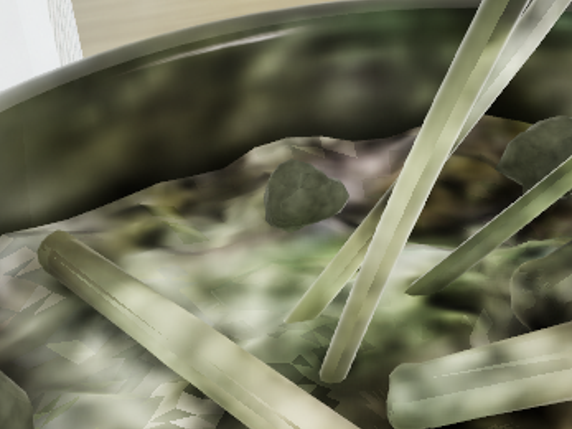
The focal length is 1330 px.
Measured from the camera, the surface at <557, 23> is 10.4in away.
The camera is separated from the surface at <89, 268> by 9.4in.
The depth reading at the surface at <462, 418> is 8.0in.
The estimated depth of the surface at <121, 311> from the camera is 9.0in.
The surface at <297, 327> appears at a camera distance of 9.0in.
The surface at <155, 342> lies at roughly 8.6in from the camera.
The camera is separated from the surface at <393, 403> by 7.9in.
